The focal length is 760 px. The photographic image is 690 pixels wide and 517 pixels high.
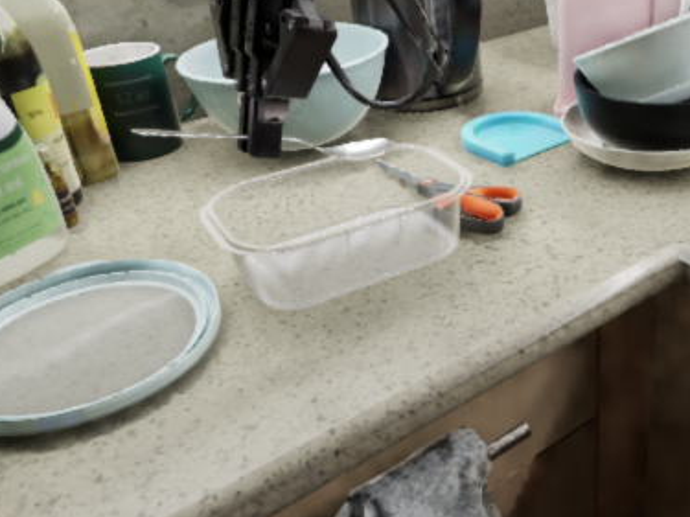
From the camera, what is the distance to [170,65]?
0.942m

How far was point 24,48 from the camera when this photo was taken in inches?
28.36

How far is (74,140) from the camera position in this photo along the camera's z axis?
0.806 m

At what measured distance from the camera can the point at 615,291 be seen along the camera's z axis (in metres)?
0.530

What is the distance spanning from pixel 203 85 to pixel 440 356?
41.6 cm

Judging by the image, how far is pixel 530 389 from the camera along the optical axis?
1.893 ft

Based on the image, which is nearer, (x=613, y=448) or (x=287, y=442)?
(x=287, y=442)

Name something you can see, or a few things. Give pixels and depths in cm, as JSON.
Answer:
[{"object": "cloth", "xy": [431, 494], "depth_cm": 48.6}, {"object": "round lid", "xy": [35, 370], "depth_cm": 54.4}]

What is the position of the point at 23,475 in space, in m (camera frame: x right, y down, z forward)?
(-0.176, 0.123, 0.461)

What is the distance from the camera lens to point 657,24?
2.425 ft

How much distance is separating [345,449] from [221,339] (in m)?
0.146

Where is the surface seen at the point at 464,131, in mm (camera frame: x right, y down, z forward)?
(128, -133, 799)

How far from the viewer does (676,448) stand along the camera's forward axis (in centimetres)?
67.4

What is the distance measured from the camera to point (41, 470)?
18.21 inches

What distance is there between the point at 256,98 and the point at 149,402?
20.3 cm

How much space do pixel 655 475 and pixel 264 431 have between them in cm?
45.7
